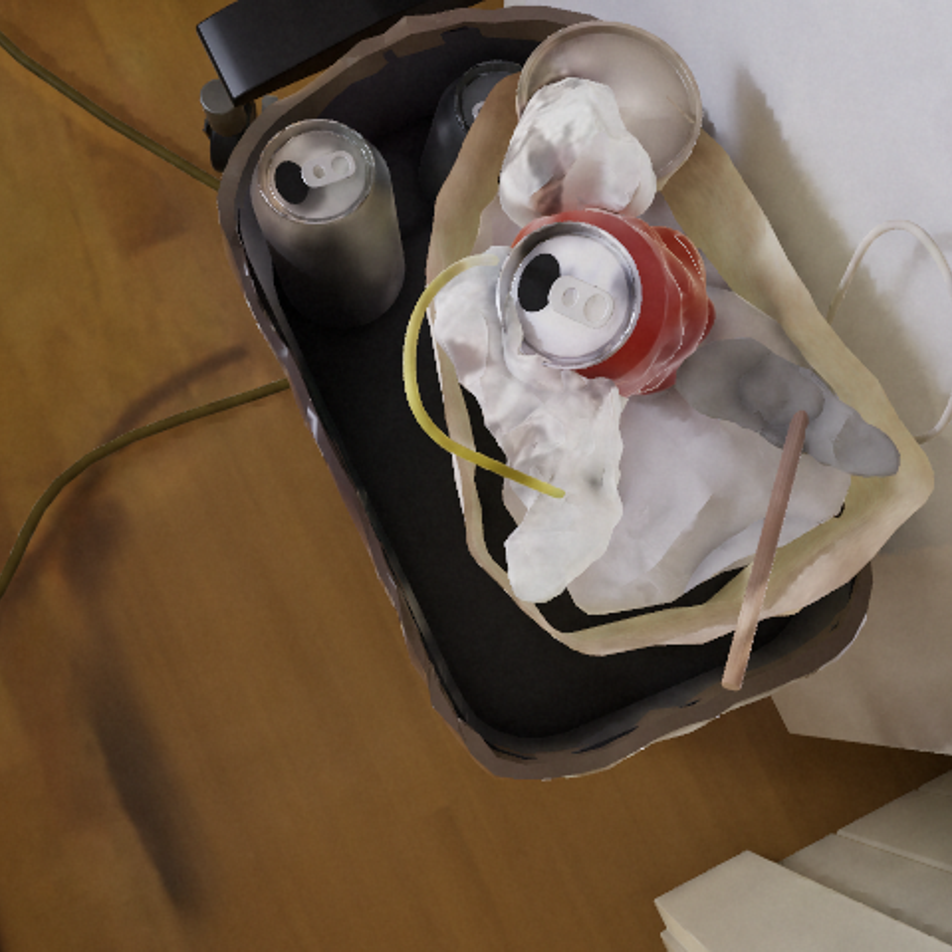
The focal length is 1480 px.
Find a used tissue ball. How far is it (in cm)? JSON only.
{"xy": [558, 137], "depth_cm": 58.6}
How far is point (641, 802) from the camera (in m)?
1.212
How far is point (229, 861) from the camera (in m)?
1.176
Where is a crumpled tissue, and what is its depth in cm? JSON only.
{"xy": [560, 528], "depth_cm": 51.0}
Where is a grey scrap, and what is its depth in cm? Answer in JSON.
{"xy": [754, 391], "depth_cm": 57.2}
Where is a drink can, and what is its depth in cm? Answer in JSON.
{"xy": [346, 270], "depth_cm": 71.8}
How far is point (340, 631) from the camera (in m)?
1.212
